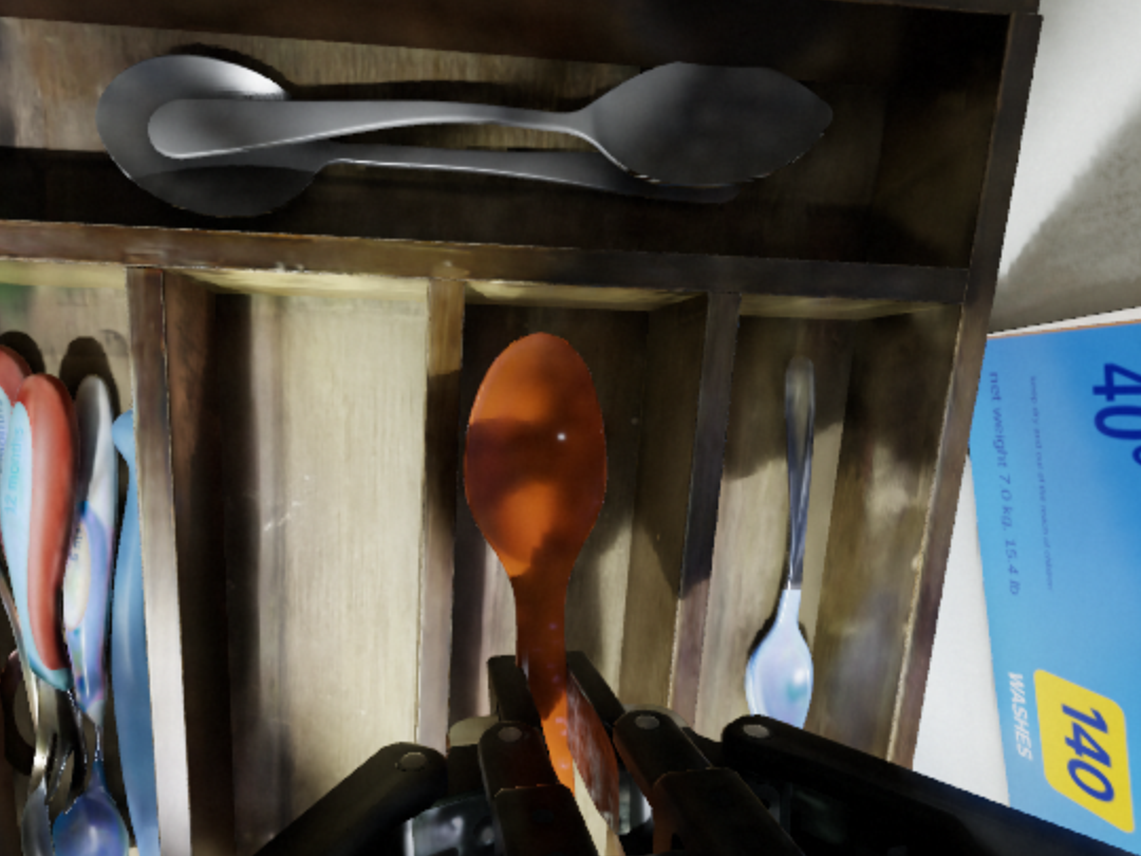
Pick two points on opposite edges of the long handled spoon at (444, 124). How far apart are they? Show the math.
Physical size ≈ 18.9 cm
Endpoints: (147, 124), (827, 124)
Apparent size = 827 − 147 = 680 px
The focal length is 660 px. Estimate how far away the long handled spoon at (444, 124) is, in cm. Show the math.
Depth = focal length × physical size / apparent size = 660 × 18.9 / 680 = 18.3 cm
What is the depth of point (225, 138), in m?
0.172
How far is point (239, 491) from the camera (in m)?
0.206
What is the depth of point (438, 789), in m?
0.112
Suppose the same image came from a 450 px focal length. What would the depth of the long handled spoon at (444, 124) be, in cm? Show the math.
Depth = focal length × physical size / apparent size = 450 × 18.9 / 680 = 12.5 cm
